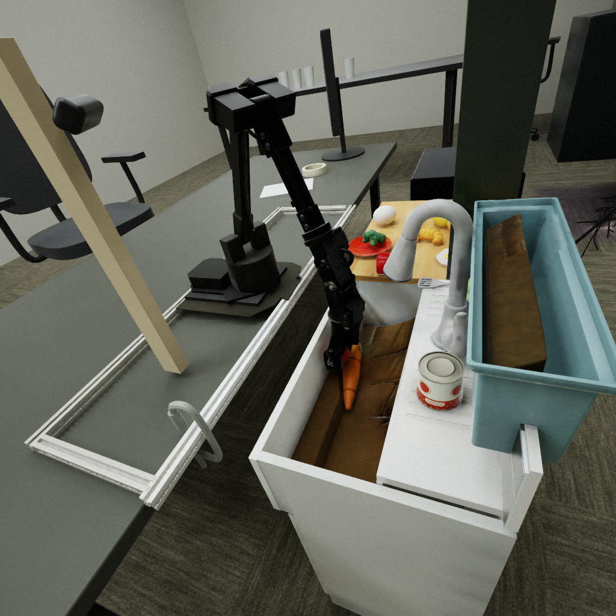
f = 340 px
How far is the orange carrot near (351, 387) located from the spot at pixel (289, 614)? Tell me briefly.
Roughly 540 mm in a straight line.

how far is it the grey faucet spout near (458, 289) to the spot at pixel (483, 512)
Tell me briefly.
Roughly 288 mm.

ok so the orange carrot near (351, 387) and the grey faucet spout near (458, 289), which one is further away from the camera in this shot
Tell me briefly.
The orange carrot is further.

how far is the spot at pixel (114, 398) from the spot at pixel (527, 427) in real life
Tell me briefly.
Roughly 573 mm.

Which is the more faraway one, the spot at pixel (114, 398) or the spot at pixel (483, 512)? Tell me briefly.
The spot at pixel (114, 398) is more distant.

